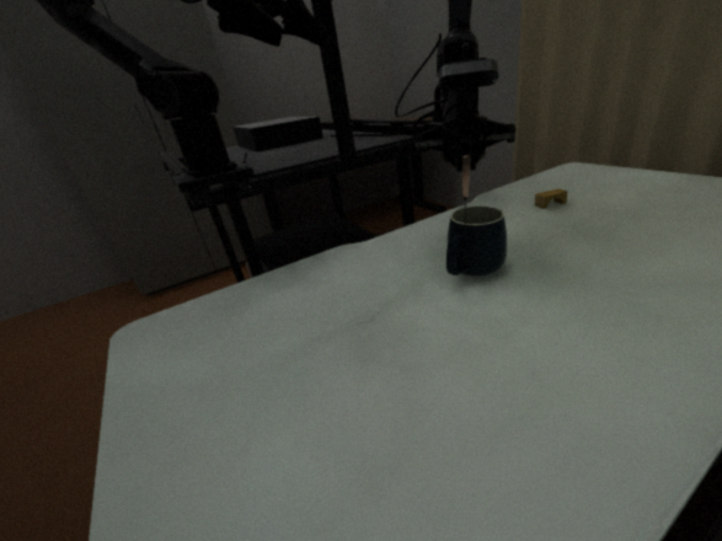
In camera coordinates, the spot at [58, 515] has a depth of 44 in.
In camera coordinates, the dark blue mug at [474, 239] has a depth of 19 in.
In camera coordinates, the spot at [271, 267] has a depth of 47 in.
